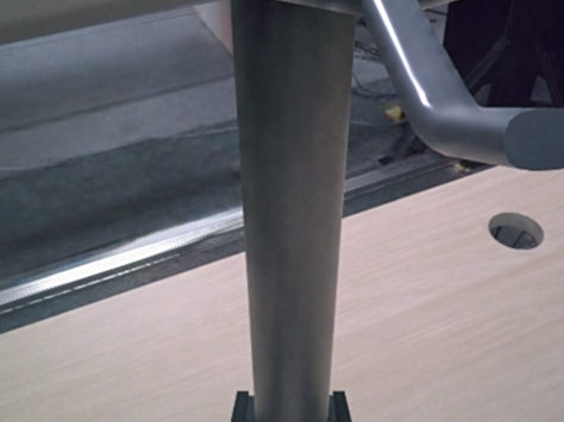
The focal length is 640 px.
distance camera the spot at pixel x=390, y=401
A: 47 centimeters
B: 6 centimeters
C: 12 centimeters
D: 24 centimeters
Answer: A
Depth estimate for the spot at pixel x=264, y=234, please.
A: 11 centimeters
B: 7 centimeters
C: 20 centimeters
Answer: A
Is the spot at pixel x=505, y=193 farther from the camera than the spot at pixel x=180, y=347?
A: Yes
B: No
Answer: A
